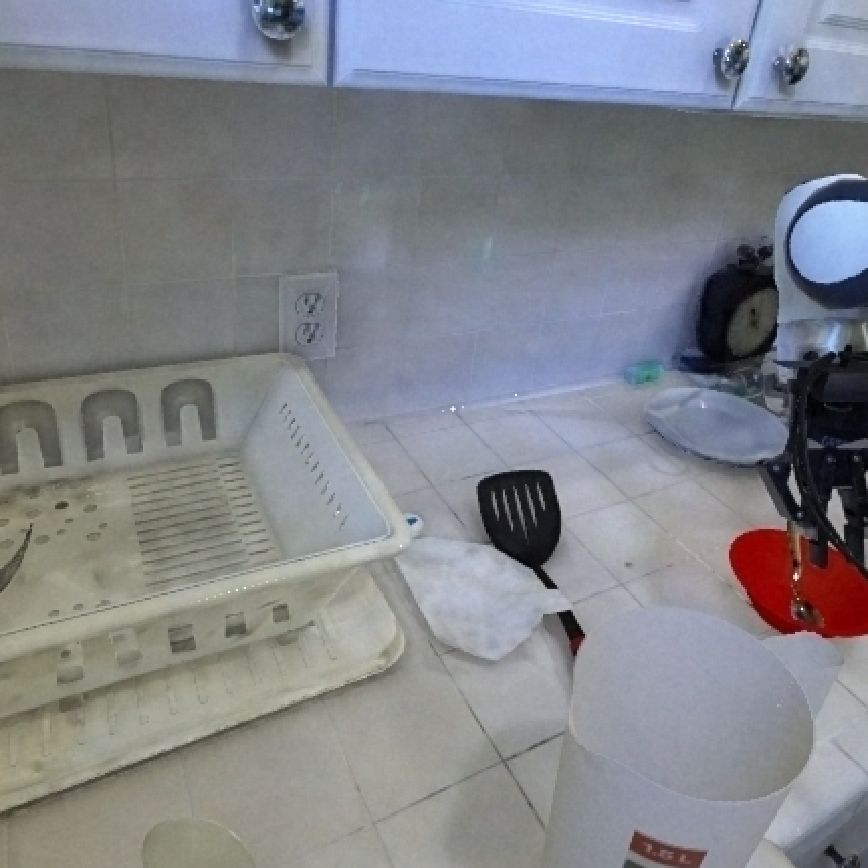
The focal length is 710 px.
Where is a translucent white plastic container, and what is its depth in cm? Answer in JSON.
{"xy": [729, 723], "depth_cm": 46.2}
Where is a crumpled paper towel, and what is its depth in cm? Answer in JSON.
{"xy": [455, 576], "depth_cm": 72.1}
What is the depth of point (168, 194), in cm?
72.6
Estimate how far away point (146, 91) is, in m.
0.68
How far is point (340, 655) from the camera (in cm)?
63.0
